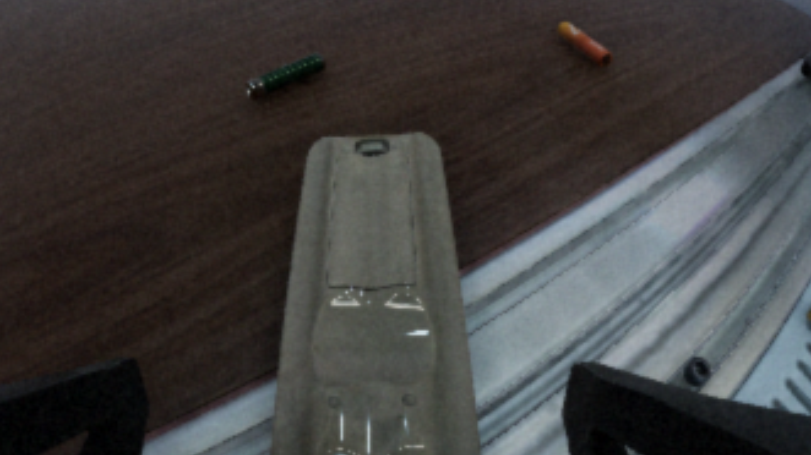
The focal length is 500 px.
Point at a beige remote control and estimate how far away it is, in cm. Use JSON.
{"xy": [339, 436], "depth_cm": 10.0}
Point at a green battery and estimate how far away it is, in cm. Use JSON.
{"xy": [268, 86], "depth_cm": 23.1}
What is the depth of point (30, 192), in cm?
19.7
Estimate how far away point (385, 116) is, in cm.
22.1
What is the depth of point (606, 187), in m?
0.192
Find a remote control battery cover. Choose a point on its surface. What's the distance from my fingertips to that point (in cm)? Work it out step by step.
Where the fingertips would meet: at (349, 399), depth: about 9.1 cm
Remote control battery cover: at (388, 250), depth: about 13.5 cm
Ahead = object depth - fingertip depth = 13.5 - 9.1 = 4.4 cm
Right of the fingertips: about 0.8 cm
Down from the fingertips: about -2.7 cm
Distance = sqrt(ahead^2 + right^2 + down^2) = sqrt(4.4^2 + 0.8^2 + (-2.7)^2) = 5.2 cm
